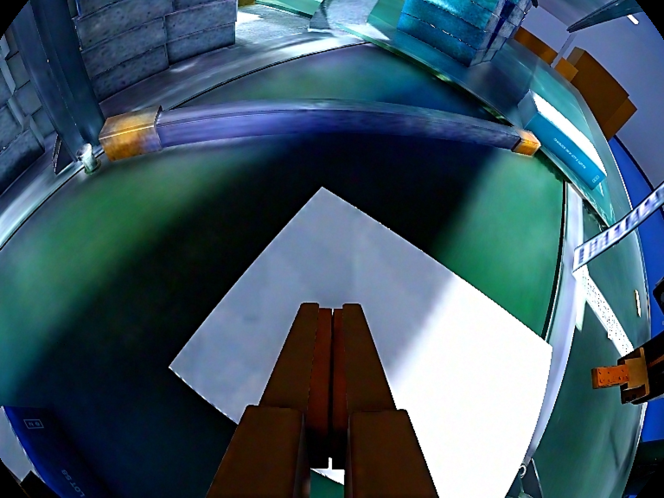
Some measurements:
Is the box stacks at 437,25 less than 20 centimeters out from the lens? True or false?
false

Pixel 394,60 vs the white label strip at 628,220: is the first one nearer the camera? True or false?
false

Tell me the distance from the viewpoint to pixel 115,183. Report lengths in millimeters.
around 160 millimeters

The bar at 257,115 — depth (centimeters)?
around 18.7 centimeters

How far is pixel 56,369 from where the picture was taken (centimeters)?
around 9.3 centimeters

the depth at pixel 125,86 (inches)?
around 8.3 inches

